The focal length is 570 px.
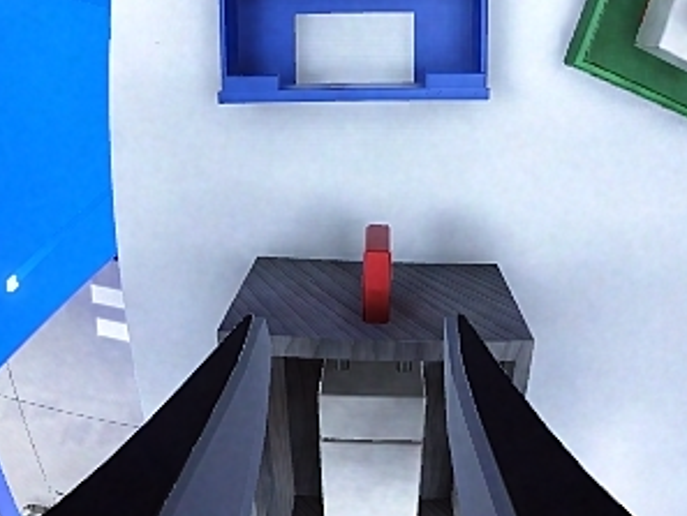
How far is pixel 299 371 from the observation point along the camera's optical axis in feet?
0.540

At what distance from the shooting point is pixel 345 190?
0.492ft

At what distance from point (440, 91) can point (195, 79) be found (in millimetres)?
65

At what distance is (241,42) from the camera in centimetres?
13.4

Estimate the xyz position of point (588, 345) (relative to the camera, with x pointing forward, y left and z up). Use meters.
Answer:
(0.165, -0.075, -0.030)

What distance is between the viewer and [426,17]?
128mm

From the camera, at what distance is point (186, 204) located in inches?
6.11

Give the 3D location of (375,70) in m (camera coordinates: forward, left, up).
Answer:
(0.137, -0.008, 0.047)

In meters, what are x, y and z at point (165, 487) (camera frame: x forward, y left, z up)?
(0.070, 0.024, -0.031)

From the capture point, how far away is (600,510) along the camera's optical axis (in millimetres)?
61

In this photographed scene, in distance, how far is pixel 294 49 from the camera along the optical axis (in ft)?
0.443

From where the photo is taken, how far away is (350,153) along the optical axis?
0.479 feet

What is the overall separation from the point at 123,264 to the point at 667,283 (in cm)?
16.5

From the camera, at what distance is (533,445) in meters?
0.072

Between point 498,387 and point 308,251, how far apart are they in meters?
0.084
